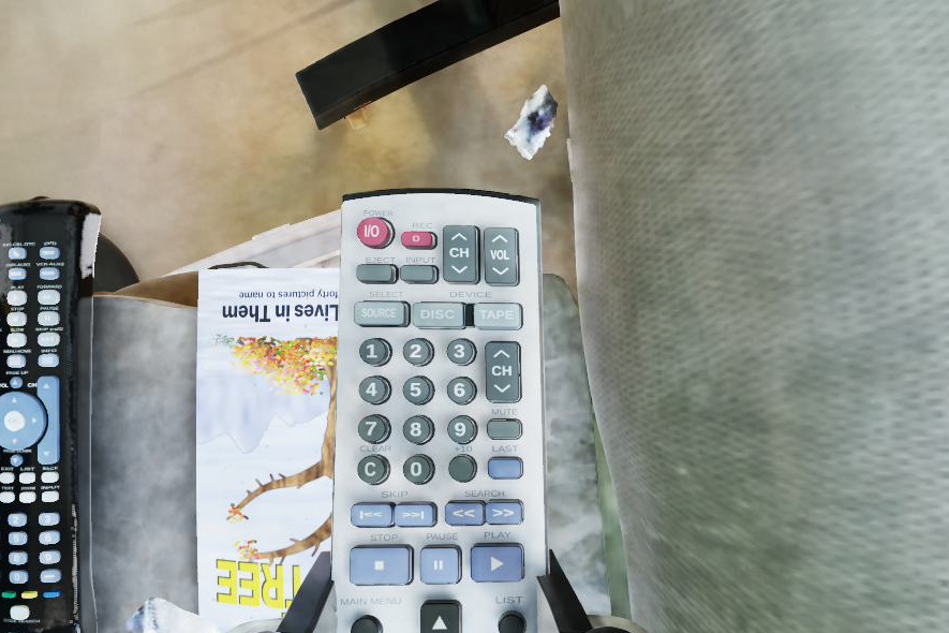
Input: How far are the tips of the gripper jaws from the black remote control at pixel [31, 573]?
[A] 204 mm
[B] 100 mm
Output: A
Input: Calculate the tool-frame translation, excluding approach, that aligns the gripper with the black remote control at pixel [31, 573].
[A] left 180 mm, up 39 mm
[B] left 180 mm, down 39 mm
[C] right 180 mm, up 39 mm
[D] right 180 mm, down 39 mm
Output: B
